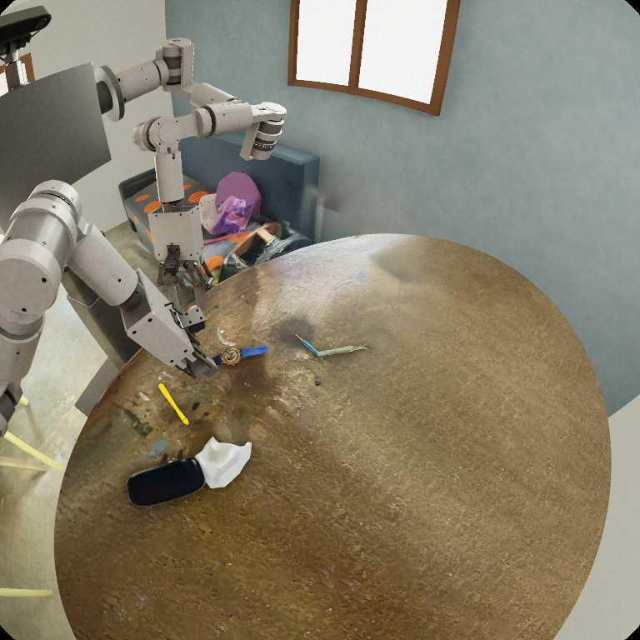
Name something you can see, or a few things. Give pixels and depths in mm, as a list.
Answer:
- purple bag (227,214): 1740 mm
- white tissue (226,468): 423 mm
- watch (248,351): 569 mm
- glossy black case (152,487): 366 mm

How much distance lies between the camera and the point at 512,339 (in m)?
0.637

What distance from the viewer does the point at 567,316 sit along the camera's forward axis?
3.551 feet

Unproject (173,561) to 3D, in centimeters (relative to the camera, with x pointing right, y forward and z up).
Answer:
(-21.8, 31.7, -36.0)

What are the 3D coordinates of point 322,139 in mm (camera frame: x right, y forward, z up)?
(17, 1530, 1029)

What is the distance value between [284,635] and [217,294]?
2.206 feet

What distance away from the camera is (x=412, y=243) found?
0.857m

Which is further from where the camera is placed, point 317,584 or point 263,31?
point 263,31

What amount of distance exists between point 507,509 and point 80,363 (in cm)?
230.6

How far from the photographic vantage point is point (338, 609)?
29.2 centimetres

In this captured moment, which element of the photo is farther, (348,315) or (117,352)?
(117,352)

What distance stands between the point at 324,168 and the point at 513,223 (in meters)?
1.100

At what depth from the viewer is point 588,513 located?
349mm

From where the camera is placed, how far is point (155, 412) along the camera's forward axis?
0.478 m

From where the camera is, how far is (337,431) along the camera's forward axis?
48.7 cm

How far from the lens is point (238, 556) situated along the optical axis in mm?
339

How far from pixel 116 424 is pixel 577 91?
64.15 inches

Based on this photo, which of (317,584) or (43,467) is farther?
(43,467)
